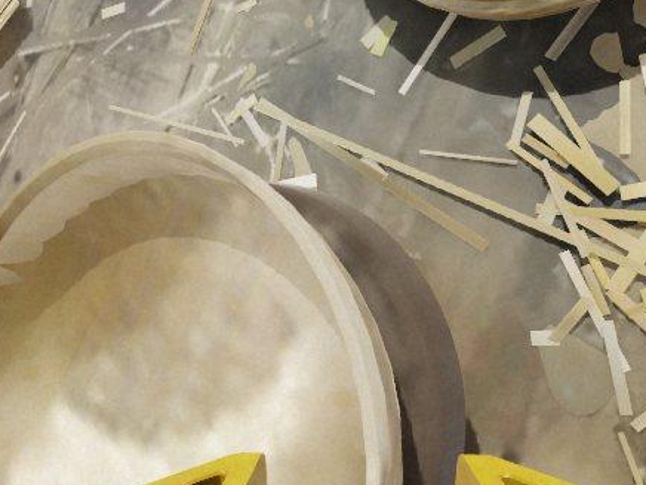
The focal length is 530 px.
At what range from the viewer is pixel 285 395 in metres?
0.149

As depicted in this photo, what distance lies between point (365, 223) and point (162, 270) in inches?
2.67

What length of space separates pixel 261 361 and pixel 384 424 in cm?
5.2

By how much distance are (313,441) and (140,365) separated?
6.8 cm

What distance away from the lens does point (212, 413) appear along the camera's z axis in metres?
0.161

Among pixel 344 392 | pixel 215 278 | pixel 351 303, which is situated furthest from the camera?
pixel 215 278

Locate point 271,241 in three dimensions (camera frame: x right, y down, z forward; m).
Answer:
(-0.015, 0.000, 0.155)

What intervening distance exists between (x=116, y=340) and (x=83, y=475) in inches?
1.90

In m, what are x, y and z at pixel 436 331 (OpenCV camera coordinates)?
(0.034, 0.027, 0.157)

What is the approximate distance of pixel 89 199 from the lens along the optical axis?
18.0cm

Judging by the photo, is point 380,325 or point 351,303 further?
point 380,325

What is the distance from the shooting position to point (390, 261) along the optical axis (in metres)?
0.159

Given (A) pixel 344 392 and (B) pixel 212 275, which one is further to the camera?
(B) pixel 212 275

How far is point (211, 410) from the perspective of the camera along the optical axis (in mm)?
161

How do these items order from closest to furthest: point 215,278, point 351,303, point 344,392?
1. point 351,303
2. point 344,392
3. point 215,278

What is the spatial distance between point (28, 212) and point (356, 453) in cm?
12.7

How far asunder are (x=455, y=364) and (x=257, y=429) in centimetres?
6.2

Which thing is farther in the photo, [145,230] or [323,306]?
[145,230]

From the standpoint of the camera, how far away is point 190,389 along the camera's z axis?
0.545ft

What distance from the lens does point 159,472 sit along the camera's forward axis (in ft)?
0.555

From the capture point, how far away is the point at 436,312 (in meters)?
0.163

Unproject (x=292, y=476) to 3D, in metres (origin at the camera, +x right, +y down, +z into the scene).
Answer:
(-0.008, 0.064, 0.146)

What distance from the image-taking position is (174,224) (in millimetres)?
174
